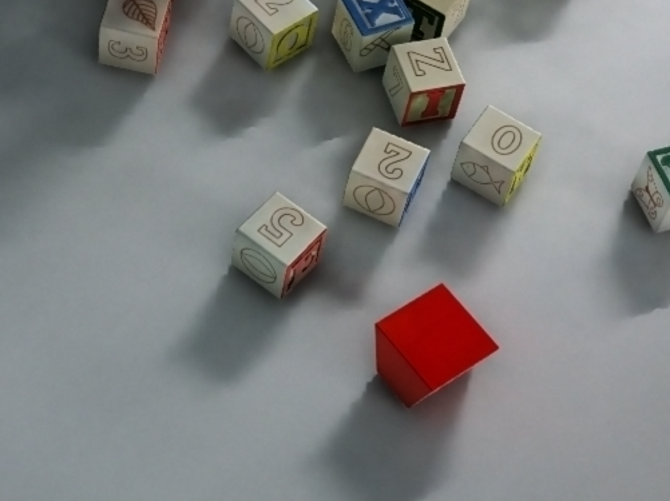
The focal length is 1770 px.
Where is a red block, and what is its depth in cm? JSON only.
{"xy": [413, 368], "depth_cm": 77.6}
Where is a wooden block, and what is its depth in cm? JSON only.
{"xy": [137, 14], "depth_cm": 87.3}
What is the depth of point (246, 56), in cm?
90.6
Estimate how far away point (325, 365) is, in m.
0.808
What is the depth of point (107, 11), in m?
0.871
